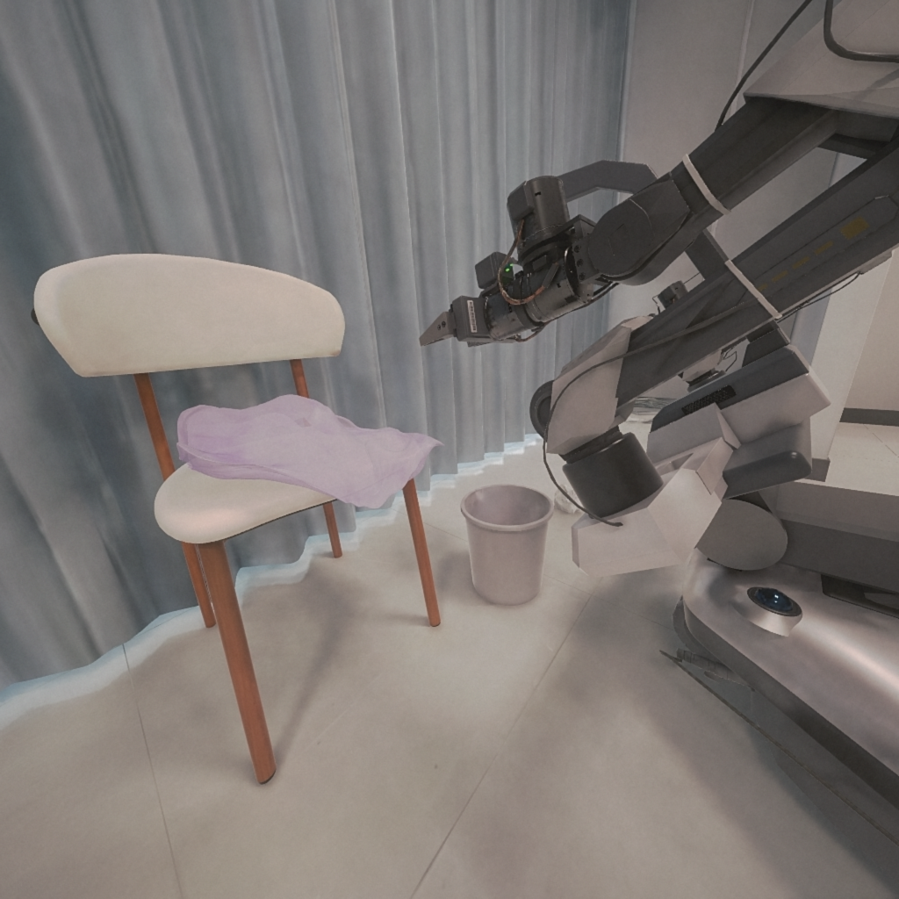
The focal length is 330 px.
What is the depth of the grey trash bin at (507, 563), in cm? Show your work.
Actual size ≈ 30.9 cm
Opposite edges: (507, 483), (507, 605)
Size in pixels = 605 − 483 = 122 px
Distance = focal length × actual size ÷ size in pixels = 330 × 30.9 ÷ 122 = 83.6 cm
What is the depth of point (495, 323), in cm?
39.2
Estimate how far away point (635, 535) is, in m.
0.302
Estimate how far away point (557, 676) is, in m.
0.639
